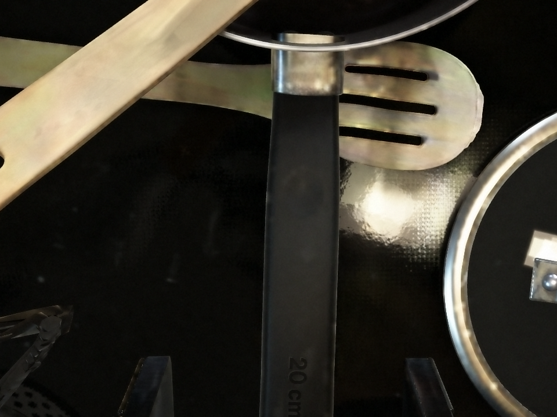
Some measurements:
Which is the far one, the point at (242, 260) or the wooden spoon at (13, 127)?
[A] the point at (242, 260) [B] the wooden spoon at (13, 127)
[A] the point at (242, 260)
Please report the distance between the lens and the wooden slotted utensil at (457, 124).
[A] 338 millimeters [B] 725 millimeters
[A] 338 millimeters
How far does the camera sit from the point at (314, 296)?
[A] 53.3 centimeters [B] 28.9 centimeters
[B] 28.9 centimeters
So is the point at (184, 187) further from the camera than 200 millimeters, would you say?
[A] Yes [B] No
[A] Yes
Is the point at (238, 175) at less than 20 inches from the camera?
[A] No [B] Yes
[B] Yes
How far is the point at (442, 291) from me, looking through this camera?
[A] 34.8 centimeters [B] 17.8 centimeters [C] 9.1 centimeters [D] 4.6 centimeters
[A] 34.8 centimeters
